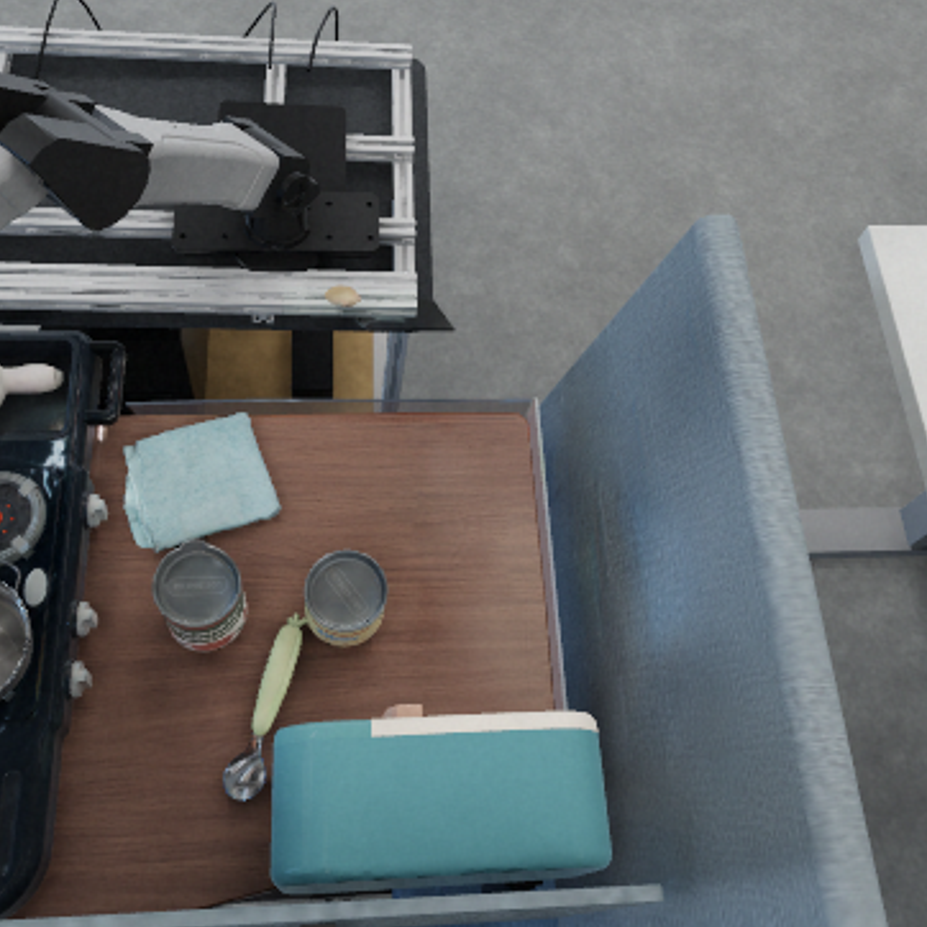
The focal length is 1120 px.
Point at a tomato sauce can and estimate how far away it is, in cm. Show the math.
Pixel: (193, 618)
Edge pixels: (164, 615), (240, 574)
Apparent size = sqrt((240 - 164)^2 + (615 - 574)^2) = 86 px
Real size: about 6.4 cm
Depth = focal length * real size / apparent size = 1120 * 6.4 / 86 = 83.3 cm
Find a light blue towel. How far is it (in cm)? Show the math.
Pixel: (162, 475)
Edge pixels: (126, 502), (263, 461)
Apparent size = sqrt((263 - 126)^2 + (502 - 461)^2) = 143 px
Real size: about 12.2 cm
Depth = focal length * real size / apparent size = 1120 * 12.2 / 143 = 95.6 cm
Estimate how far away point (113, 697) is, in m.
0.898
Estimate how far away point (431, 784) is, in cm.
74.2
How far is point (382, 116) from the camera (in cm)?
125.5
